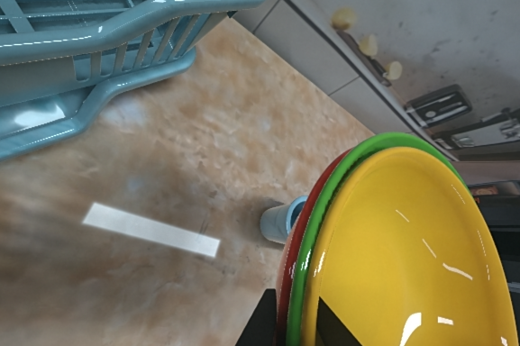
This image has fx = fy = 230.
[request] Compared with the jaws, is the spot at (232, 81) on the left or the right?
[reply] Left
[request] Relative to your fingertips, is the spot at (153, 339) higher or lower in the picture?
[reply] Lower
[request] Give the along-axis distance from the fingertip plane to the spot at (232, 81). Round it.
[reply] 34 centimeters
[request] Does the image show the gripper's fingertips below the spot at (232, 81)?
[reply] Yes
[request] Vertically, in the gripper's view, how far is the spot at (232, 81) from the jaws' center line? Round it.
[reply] 14 centimeters up
